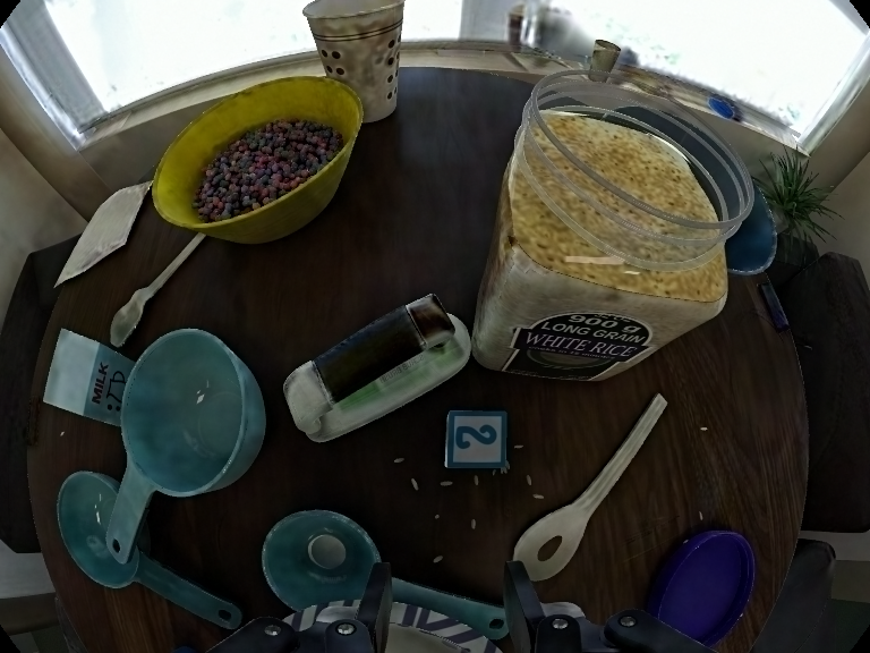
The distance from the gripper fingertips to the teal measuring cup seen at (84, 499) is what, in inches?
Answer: 10.5 inches
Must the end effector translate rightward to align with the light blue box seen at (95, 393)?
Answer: no
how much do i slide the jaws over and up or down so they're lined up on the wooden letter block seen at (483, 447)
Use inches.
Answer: 0.8 inches to the right and 1.6 inches up
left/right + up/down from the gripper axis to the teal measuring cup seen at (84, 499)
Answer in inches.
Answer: 10.3 inches to the left and 1.1 inches down
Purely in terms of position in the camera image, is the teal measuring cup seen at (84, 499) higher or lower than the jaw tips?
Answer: higher
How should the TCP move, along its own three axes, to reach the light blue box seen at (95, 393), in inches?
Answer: 9.1 inches to the left, 2.2 inches up and 1.7 inches forward
